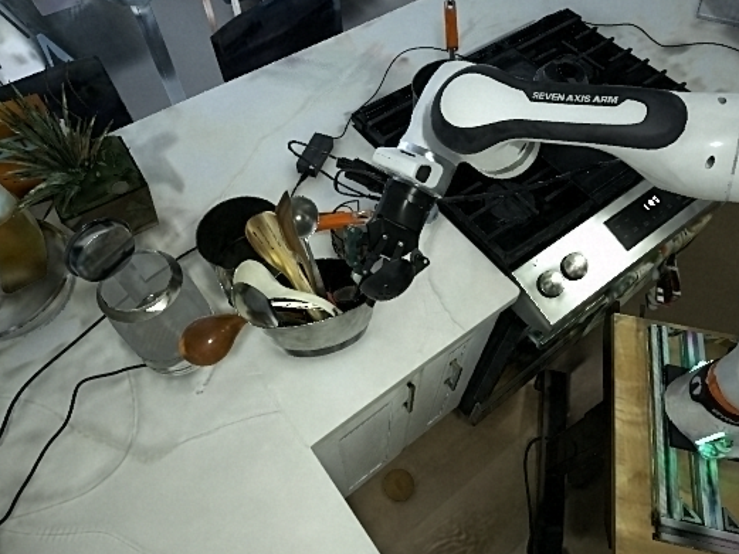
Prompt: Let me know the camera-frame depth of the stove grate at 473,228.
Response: ~1.08 meters.

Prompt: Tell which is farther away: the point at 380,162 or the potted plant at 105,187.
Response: The potted plant at 105,187.

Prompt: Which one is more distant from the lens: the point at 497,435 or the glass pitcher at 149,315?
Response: The point at 497,435.

